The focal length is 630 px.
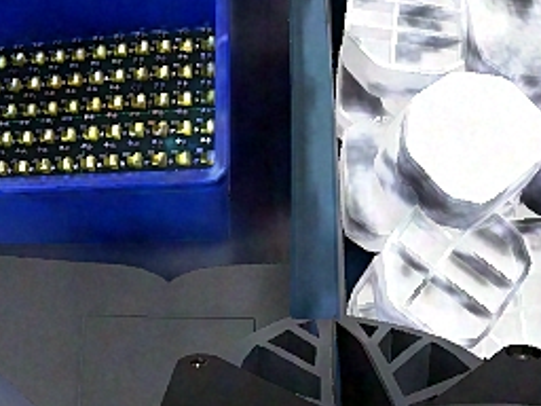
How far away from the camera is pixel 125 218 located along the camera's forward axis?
2.970ft

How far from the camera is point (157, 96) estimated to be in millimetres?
1017

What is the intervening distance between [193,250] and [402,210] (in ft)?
2.767

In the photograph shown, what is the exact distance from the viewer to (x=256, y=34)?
116.0 cm

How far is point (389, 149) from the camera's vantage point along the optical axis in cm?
18.5

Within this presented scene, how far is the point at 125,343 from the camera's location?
0.895 m

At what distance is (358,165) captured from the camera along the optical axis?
208 mm

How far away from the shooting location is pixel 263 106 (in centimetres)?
110.3

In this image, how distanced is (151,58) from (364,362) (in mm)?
1012

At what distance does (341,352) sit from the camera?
0.131 meters

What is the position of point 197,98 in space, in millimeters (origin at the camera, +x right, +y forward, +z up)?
(-121, 1026, 173)

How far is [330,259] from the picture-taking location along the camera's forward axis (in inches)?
5.61

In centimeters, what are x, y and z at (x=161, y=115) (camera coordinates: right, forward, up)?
(-17.7, 100.4, 14.2)

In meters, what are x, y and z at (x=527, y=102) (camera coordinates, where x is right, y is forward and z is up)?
(0.077, 0.176, 0.030)
